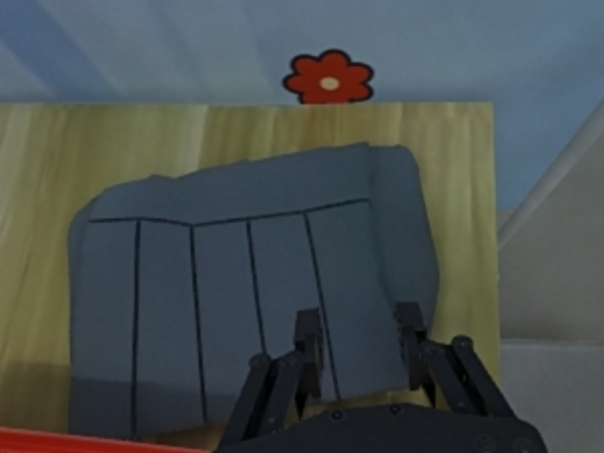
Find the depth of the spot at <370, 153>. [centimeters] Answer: approx. 36.3 centimeters
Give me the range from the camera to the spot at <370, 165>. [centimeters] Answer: approx. 36.0 centimeters
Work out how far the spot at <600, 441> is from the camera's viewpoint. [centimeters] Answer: approx. 66.6 centimeters
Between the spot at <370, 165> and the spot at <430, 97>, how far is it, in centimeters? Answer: approx. 10.2 centimeters
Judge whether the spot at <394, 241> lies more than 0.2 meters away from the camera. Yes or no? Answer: yes
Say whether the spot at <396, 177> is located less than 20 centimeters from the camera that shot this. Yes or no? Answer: no
